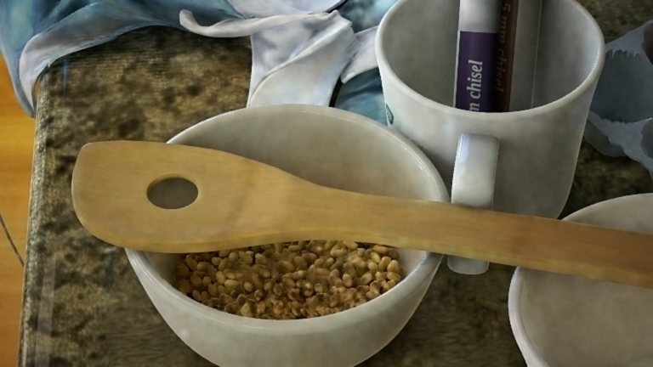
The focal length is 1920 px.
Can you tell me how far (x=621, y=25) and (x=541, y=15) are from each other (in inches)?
5.12

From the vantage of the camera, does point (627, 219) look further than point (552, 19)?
No

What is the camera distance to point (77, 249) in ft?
2.761

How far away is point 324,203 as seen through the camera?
0.757 meters

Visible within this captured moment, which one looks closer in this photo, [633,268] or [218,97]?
[633,268]

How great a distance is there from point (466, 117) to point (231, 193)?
98 mm

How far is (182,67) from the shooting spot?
0.932m

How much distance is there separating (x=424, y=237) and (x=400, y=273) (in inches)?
2.17

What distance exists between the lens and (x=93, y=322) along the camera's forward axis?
0.809m

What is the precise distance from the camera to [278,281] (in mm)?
794

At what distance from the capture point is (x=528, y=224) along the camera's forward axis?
2.444ft

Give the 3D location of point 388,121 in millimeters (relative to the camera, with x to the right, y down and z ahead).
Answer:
(27, -27, 816)

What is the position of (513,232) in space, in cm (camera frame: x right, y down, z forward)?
(7.2, 1.9, 74.2)

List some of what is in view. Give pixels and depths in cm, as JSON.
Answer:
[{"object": "wooden spatula", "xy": [100, 183], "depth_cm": 77.4}]

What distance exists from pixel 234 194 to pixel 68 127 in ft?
0.529

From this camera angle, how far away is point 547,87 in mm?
849

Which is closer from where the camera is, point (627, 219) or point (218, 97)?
point (627, 219)

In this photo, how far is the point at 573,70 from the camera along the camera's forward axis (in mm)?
828
